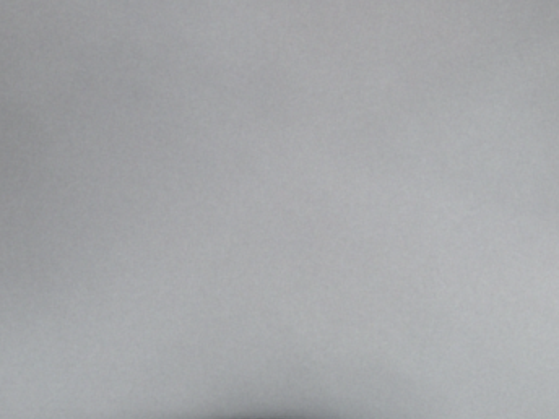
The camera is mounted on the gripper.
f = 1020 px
camera to the surface at (366, 333) distance pls
Round it. Don't use digits.

twenty-eight centimetres

Measure how far the surface at (127, 205) and the surface at (366, 333) are from each other. Round it. Don't use digits.

eight centimetres

Taking 50 centimetres as the threshold, is the surface at (127, 408) beyond it from the camera?

no

How far is the surface at (60, 36) away from the surface at (127, 408)? Round it. Don't use digits.

eleven centimetres

The surface at (314, 75) is how far from the camera? Round it. Don't use digits.

twenty-five centimetres

What's the depth of the surface at (60, 36) in this frame? Round it. Don't use digits.

twenty-four centimetres

